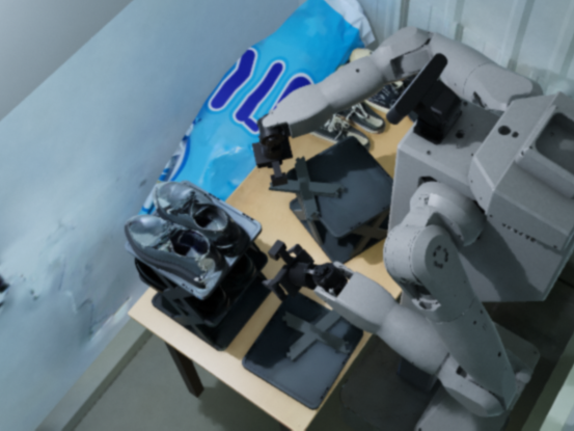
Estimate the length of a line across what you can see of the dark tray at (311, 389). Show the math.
Actual size ≈ 24.5 cm
Opposite edges: (265, 325), (340, 371)
Size in pixels = sqrt((340 - 265)^2 + (371 - 325)^2) = 88 px
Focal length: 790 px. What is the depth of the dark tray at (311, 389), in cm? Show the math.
Distance from the camera = focal length * actual size / size in pixels = 790 * 24.5 / 88 = 219.9 cm
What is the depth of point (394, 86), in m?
2.57
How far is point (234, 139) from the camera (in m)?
2.57
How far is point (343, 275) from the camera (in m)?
1.87
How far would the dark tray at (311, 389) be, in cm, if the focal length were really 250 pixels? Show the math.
Distance from the camera = focal length * actual size / size in pixels = 250 * 24.5 / 88 = 69.6 cm
